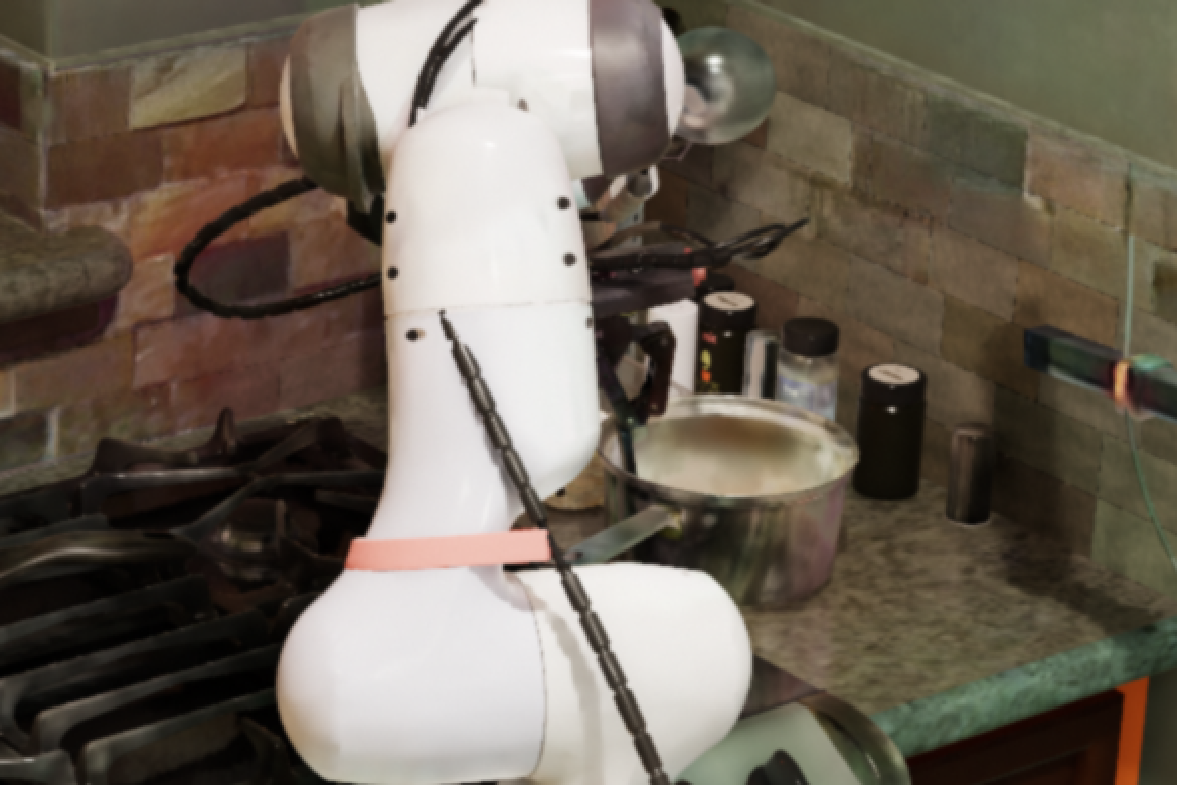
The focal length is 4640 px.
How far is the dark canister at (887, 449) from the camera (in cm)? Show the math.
Real size: about 9.7 cm
Edge pixels: (883, 500), (895, 364)
Size in pixels = sqrt((895 - 883)^2 + (500 - 364)^2) = 137 px
Distance = focal length * real size / size in pixels = 4640 * 9.7 / 137 = 328.5 cm
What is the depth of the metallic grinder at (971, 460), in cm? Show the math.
Real size: about 7.4 cm
Edge pixels: (966, 527), (974, 422)
Size in pixels = sqrt((974 - 966)^2 + (527 - 422)^2) = 105 px
Distance = focal length * real size / size in pixels = 4640 * 7.4 / 105 = 327.0 cm
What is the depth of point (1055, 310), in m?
3.202
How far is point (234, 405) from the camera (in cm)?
337.1
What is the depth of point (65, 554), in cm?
290.8
